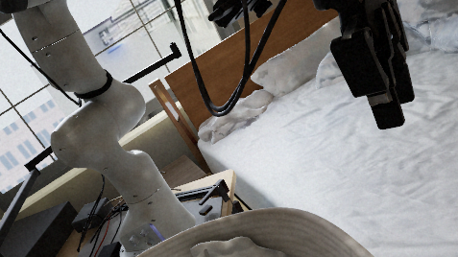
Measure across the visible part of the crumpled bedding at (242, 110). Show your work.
Real span ≈ 38.0 cm
Edges: (200, 138), (270, 93)
Apparent span = √((270 - 200)² + (138 - 93)²) = 83 px
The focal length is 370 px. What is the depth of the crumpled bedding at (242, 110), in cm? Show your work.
Distance = focal length × real span / apparent span = 370 × 38.0 / 83 = 169.4 cm
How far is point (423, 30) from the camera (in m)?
1.351
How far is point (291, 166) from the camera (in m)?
1.202
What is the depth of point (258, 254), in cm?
50.4
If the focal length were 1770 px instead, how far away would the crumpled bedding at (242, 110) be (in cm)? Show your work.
Distance = focal length × real span / apparent span = 1770 × 38.0 / 83 = 810.4 cm
